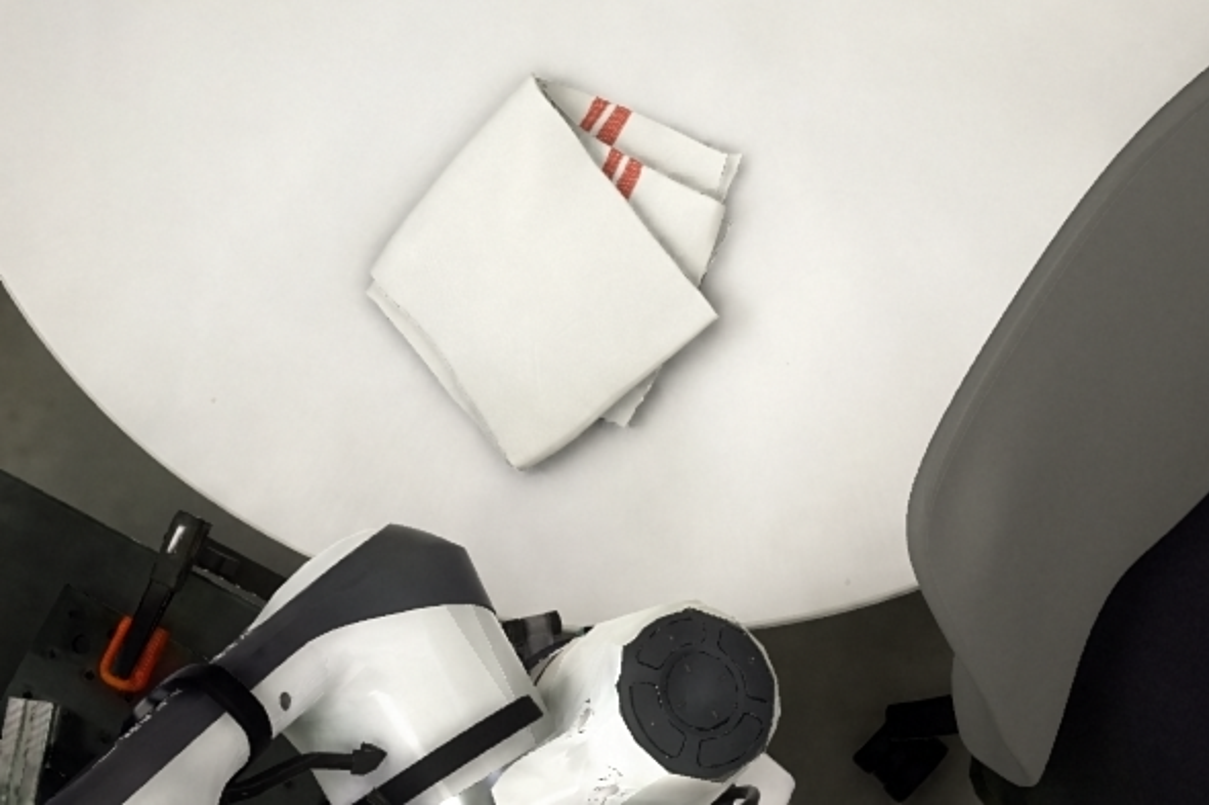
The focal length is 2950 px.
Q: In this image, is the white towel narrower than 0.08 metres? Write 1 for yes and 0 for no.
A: 0
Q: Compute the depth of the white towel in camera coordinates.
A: I'd say 1.7 metres.
